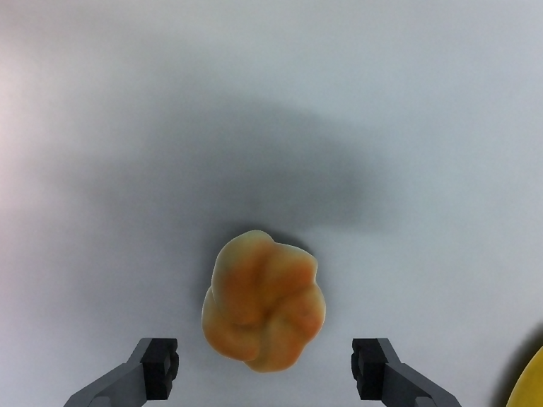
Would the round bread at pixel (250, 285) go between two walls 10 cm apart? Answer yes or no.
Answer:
Yes.
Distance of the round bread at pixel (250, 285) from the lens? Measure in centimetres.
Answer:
21.1 cm.
